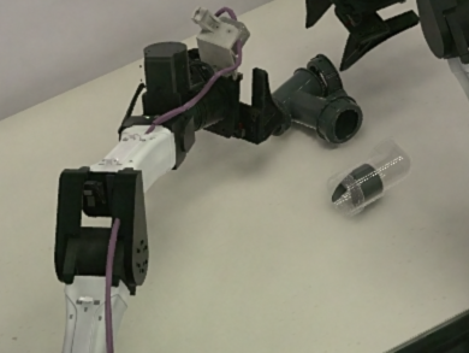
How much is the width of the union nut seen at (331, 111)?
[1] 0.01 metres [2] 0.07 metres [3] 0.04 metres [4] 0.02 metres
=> 2
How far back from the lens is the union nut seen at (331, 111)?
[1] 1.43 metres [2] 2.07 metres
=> 2
